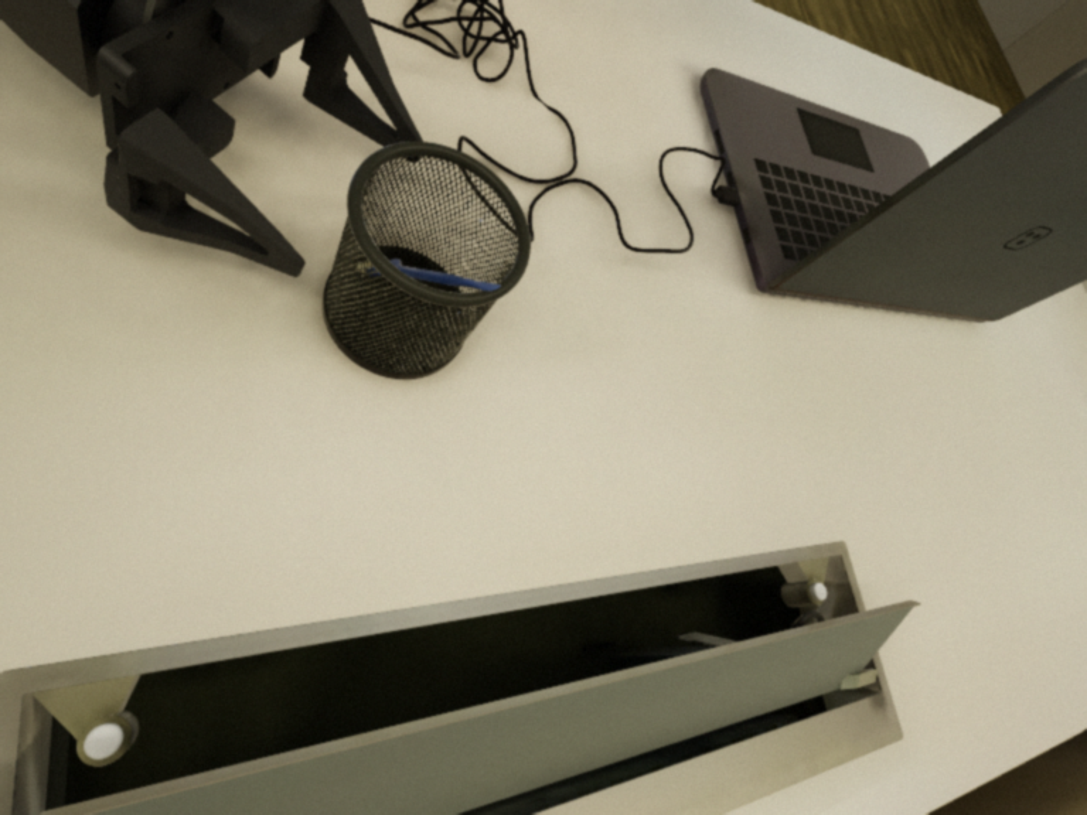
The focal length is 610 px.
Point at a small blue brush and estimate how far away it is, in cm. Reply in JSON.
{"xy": [446, 276], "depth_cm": 30.1}
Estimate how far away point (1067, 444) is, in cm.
68.2
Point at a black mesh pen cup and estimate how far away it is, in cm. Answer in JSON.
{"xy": [452, 304], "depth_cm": 27.1}
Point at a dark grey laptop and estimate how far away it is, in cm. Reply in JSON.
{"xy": [842, 203], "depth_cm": 61.0}
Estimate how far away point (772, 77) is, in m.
0.666
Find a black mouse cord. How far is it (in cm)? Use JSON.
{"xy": [491, 38], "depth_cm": 45.3}
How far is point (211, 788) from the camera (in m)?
0.207
